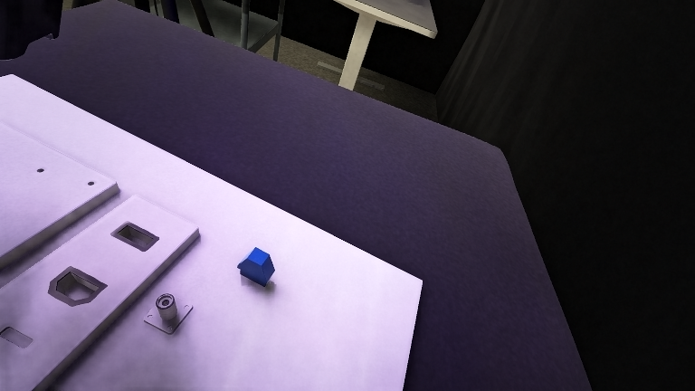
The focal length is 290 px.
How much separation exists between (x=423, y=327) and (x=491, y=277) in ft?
0.306

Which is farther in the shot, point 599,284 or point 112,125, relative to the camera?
point 599,284

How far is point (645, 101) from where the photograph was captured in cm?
69.8

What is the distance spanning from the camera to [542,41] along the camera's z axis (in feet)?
4.105

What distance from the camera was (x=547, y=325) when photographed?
246mm

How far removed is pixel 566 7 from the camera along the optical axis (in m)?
1.134

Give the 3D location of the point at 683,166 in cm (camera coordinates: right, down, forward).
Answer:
(66.9, -5.9, 58.5)

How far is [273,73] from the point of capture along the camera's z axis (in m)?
0.394

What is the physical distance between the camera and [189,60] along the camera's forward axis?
0.356 m

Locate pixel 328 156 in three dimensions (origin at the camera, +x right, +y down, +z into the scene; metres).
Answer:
(-0.021, -0.042, 0.311)

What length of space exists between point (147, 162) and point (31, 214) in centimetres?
7.5

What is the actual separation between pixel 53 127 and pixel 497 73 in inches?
73.41

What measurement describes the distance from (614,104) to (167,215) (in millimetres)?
1060

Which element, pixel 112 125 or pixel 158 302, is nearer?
pixel 158 302

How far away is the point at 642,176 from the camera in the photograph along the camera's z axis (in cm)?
66.1

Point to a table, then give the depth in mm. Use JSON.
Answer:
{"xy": [387, 12], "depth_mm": 1184}

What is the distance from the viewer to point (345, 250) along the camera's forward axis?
22.9 cm

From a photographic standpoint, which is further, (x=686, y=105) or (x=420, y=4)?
(x=420, y=4)
